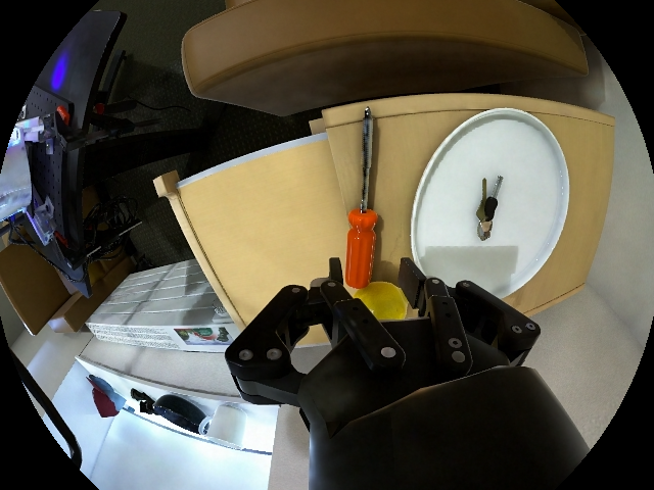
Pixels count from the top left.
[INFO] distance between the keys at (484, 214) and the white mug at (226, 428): 61.3 cm
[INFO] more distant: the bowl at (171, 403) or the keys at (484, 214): the bowl
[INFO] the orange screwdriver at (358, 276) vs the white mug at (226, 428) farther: the white mug
